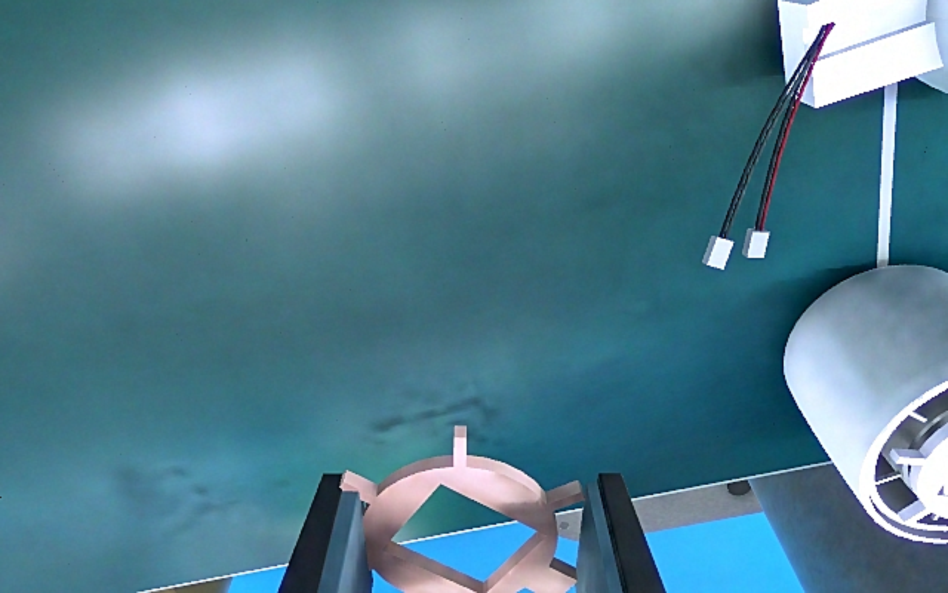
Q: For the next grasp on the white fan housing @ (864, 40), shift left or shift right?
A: right
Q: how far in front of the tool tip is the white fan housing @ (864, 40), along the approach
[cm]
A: 5.9 cm
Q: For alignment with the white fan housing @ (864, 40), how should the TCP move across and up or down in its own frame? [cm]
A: right: 8.4 cm and up: 8.2 cm
